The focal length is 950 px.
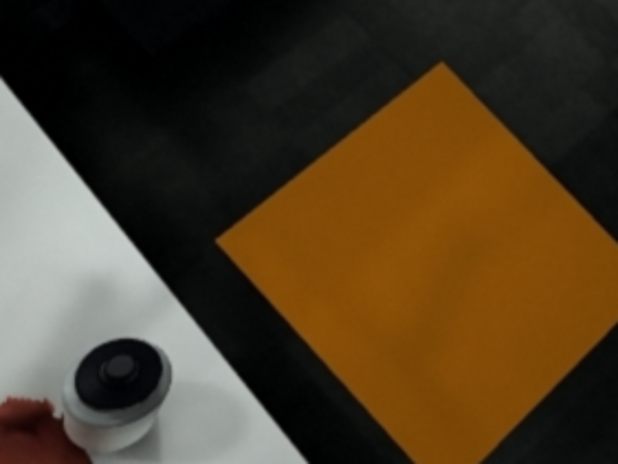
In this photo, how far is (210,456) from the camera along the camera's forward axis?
96.6 centimetres

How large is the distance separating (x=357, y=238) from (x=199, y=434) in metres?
0.96

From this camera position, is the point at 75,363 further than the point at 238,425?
No

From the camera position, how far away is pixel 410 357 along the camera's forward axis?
182.1 cm

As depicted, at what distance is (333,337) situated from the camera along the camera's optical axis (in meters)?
1.80

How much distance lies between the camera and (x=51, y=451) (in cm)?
92.6

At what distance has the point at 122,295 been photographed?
1.01 meters

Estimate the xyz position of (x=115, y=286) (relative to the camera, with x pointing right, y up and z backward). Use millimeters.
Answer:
(-206, -59, -1010)

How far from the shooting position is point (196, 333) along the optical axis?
3.314ft

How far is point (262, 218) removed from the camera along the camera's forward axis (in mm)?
1861

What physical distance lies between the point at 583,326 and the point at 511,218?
26.1 centimetres

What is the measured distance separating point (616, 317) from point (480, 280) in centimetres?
29.3

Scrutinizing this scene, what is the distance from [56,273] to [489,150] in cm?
122.2

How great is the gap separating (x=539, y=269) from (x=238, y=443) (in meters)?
1.12

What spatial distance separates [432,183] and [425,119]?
0.14m

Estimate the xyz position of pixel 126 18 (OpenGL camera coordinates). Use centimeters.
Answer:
(-34.2, 39.9, -180.3)

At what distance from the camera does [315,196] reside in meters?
1.90

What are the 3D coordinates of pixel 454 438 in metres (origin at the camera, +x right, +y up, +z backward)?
(0.273, -0.389, -1.781)

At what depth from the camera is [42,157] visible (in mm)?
1046
